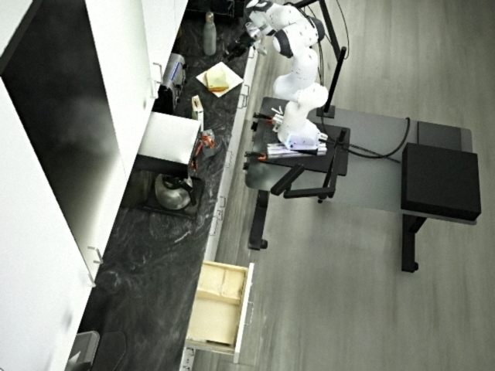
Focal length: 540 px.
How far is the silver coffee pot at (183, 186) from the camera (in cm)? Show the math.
Actual size ≈ 17.9 cm
Edge pixels: (155, 191), (194, 191)
Size in the image = 194 - 155 = 39 px
Depth = focal length * actual size / size in the image = 540 * 17.9 / 39 = 247.8 cm
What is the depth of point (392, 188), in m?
2.746
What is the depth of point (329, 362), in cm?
299.5
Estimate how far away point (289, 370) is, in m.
2.959
